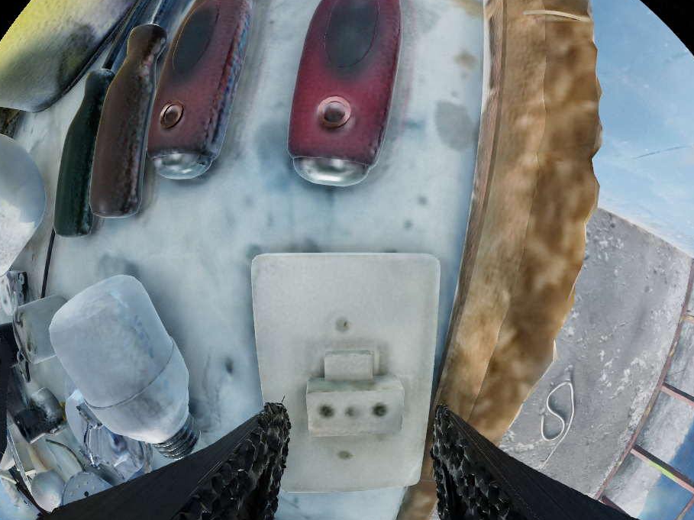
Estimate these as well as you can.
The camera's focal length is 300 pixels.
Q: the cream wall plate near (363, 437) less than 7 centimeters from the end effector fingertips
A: yes
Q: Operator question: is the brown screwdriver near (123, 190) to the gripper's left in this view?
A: yes
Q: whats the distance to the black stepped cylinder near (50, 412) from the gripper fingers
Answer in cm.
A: roughly 24.2 centimeters
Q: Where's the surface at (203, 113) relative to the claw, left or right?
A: left
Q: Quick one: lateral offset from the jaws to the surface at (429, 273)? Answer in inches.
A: right 1.0 inches
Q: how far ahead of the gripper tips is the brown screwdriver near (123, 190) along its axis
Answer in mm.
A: roughly 27 millimeters
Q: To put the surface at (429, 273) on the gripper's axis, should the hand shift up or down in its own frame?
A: up
